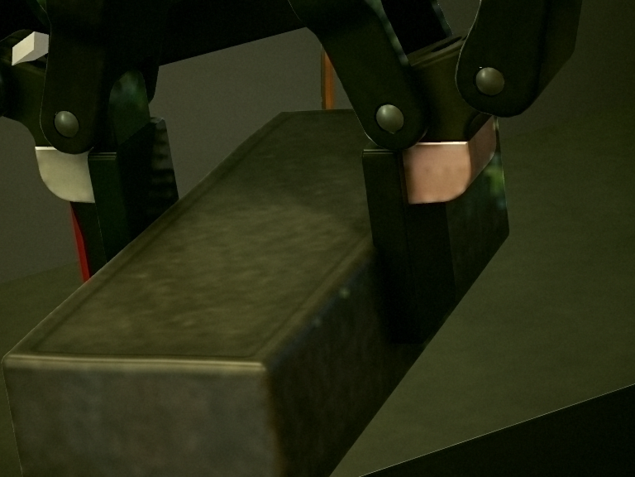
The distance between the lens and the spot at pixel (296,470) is 34.0 centimeters.
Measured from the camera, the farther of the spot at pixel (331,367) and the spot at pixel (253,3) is the spot at pixel (253,3).
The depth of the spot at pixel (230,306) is 35.6 centimeters.
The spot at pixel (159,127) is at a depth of 40.1 centimeters.
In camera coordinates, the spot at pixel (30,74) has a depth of 38.8 centimeters.
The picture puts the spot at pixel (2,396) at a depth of 236.1 centimeters.
